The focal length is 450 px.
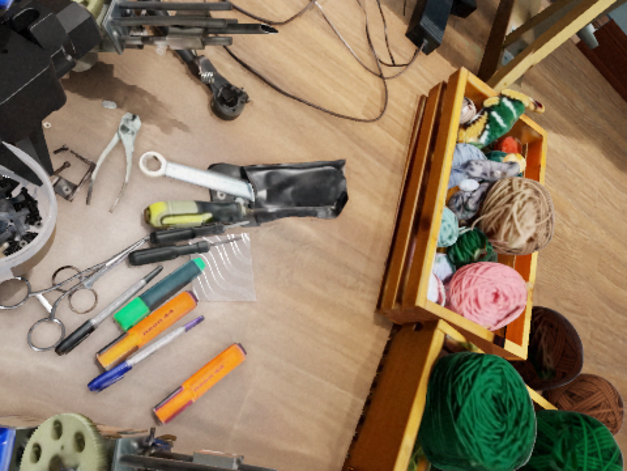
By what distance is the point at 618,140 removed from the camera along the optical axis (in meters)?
1.196

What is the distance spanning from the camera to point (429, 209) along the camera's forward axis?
2.168 ft

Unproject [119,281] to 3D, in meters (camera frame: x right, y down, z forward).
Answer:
(-0.217, 0.052, 0.497)

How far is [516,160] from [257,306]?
48.0 centimetres

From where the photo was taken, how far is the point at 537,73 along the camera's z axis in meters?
1.067

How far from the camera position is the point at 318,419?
582 mm

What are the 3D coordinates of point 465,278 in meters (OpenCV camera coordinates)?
(0.218, 0.061, 0.658)

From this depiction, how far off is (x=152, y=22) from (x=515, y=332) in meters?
0.634

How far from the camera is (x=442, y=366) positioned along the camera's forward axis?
565mm

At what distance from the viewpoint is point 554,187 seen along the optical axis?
991 mm

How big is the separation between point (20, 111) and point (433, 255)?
50.9 cm

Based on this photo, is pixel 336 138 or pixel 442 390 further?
pixel 336 138

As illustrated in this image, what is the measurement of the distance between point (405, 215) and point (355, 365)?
0.241 m

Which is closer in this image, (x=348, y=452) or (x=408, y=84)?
(x=348, y=452)

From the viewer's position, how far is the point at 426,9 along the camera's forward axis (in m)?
0.839

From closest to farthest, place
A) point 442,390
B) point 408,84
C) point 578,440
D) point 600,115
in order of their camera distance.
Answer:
point 442,390, point 578,440, point 408,84, point 600,115

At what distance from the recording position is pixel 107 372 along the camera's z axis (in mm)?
460
